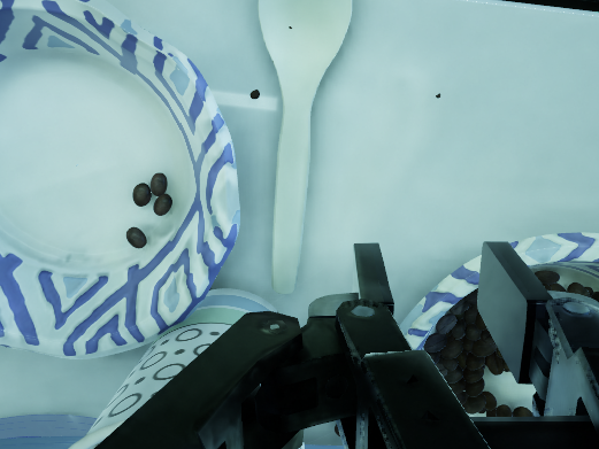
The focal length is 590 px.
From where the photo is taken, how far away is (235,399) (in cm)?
9.9

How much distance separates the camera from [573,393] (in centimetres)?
10.0

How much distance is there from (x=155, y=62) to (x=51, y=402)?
19.3 cm

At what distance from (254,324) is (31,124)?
0.188 m

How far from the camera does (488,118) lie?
254 mm

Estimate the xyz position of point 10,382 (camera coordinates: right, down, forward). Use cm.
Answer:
(-14.6, 8.0, 30.5)

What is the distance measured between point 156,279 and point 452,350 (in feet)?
0.461

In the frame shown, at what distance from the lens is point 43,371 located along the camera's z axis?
0.993ft

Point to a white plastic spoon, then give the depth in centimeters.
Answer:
(313, 20), 23.9 centimeters

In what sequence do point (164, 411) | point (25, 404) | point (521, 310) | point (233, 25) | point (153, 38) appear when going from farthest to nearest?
point (25, 404) > point (233, 25) > point (153, 38) > point (521, 310) > point (164, 411)

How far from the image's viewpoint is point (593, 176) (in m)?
0.261

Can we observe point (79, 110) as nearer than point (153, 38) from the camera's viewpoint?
No

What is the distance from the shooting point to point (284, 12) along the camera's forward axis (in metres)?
0.238

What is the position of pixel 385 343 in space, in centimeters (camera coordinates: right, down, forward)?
(1.6, 2.2, 11.0)

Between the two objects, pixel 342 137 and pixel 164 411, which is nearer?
pixel 164 411

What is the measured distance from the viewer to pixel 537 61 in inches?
9.64

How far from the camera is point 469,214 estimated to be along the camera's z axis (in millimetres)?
269

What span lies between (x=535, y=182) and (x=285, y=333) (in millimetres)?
189
